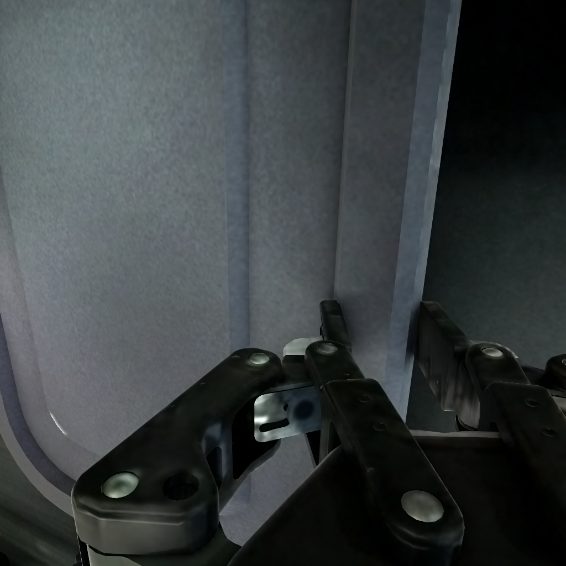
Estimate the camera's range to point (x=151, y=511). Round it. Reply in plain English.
That's 7 cm.
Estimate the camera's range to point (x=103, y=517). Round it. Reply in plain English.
That's 7 cm.
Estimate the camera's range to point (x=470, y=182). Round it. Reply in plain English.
That's 23 cm.
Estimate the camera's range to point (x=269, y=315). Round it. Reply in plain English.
That's 18 cm.
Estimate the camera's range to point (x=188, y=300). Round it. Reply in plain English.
That's 20 cm.
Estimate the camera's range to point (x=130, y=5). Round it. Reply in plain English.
That's 17 cm.
